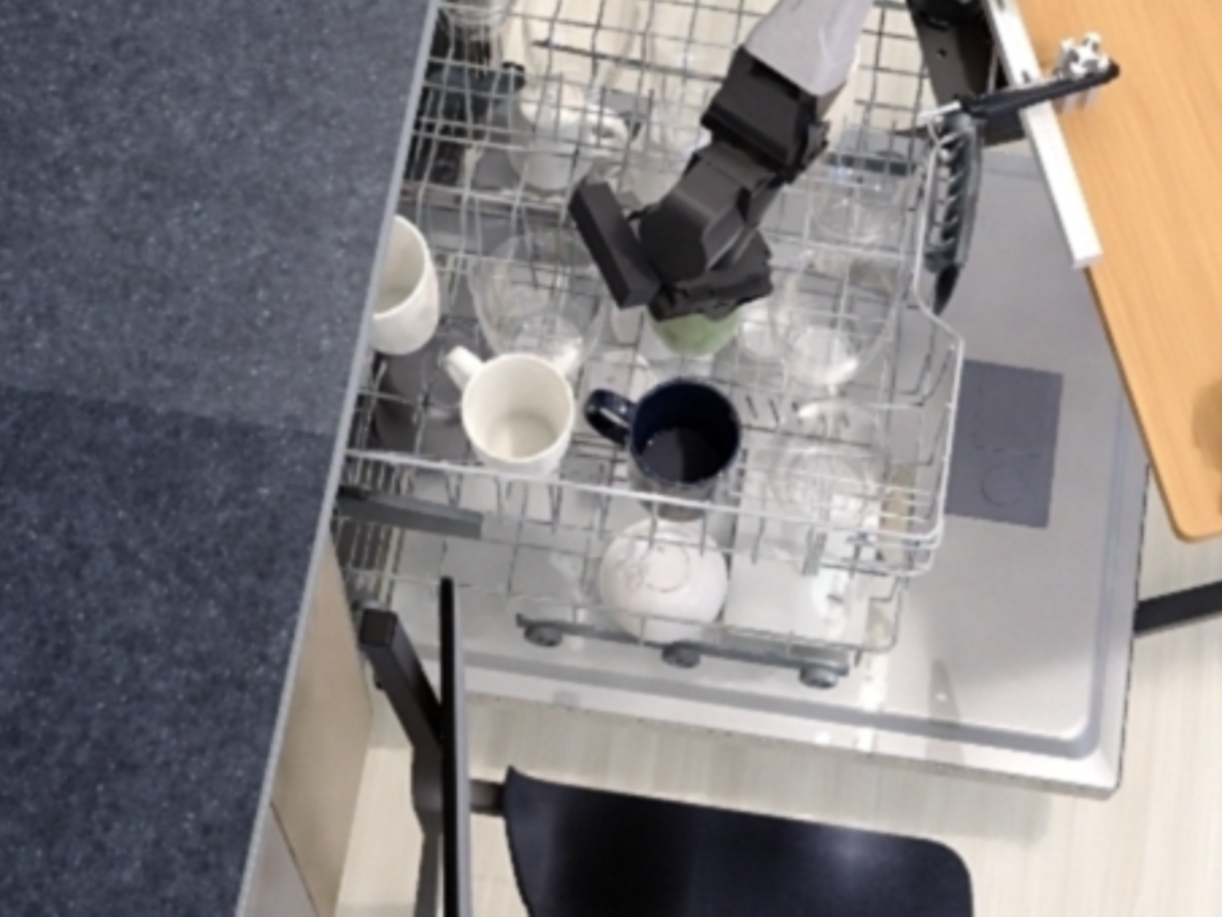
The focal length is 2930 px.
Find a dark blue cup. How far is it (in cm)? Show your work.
Pixel: (671, 461)
Edges: (586, 422), (740, 448)
Span in pixels = sqrt((740 - 586)^2 + (448 - 422)^2) = 156 px
Real span ≈ 12.3 cm
Distance = focal length * real span / span in pixels = 2930 * 12.3 / 156 = 231.0 cm
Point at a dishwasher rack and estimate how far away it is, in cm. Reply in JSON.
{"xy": [436, 217], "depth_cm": 239.2}
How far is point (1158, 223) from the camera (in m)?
2.191
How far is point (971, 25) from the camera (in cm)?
231.0
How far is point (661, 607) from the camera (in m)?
2.483
